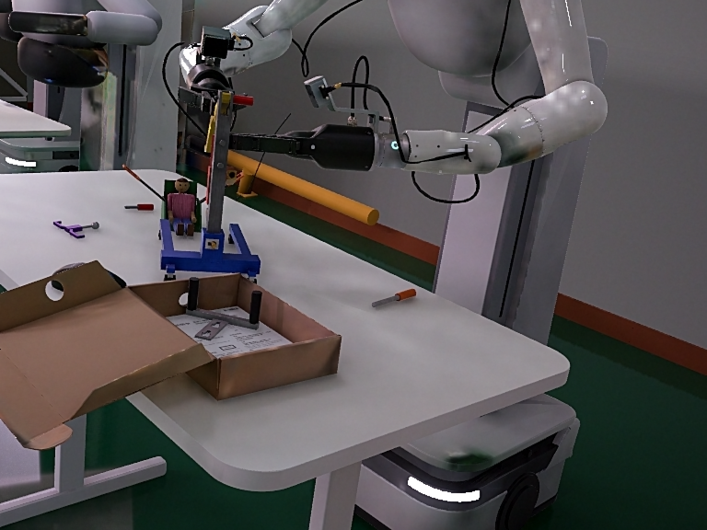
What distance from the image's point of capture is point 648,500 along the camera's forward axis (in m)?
2.258

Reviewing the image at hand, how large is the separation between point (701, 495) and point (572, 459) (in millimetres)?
367

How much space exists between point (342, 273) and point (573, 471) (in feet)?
4.247

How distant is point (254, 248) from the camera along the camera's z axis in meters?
1.468

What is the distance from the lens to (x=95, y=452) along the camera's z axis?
6.895 ft

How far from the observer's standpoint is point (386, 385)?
101.2 cm

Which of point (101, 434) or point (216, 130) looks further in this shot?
point (101, 434)

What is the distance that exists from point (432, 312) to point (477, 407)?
0.975 ft

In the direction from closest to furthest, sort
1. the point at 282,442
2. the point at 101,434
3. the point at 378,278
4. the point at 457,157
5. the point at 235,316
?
1. the point at 282,442
2. the point at 235,316
3. the point at 457,157
4. the point at 378,278
5. the point at 101,434

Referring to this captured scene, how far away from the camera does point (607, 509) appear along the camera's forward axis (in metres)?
2.184

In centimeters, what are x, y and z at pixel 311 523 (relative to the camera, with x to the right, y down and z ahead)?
(-6.0, 36.8, 114.9)

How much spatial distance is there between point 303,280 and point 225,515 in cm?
84.8

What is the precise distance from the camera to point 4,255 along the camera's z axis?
1.258 m

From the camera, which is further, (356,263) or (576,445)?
(576,445)

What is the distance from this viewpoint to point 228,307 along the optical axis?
1.166 meters

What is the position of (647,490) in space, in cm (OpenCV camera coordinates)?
(84.1, 64.6, 230.4)

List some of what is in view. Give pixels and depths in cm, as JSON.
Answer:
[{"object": "brown cardboard box", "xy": [60, 358], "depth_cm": 90.7}, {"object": "handle", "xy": [254, 315], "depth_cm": 109.6}, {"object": "grey forked bar", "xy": [220, 140], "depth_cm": 119.4}, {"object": "doll", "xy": [181, 204], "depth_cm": 152.4}]

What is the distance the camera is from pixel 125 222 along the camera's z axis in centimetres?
151.2
